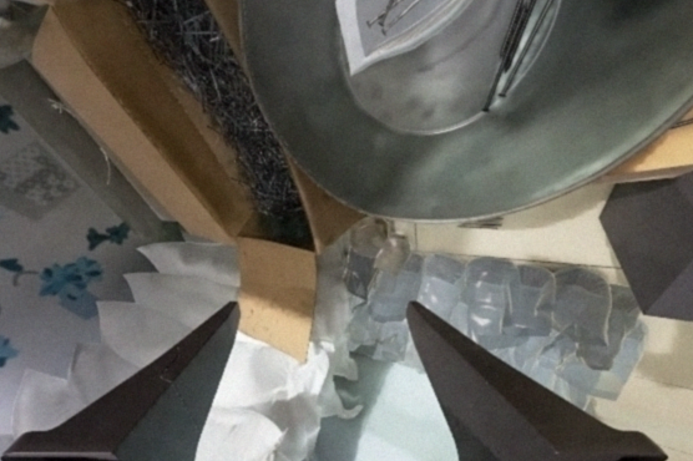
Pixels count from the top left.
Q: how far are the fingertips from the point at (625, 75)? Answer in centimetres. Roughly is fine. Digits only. 22
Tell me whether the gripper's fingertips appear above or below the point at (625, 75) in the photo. below
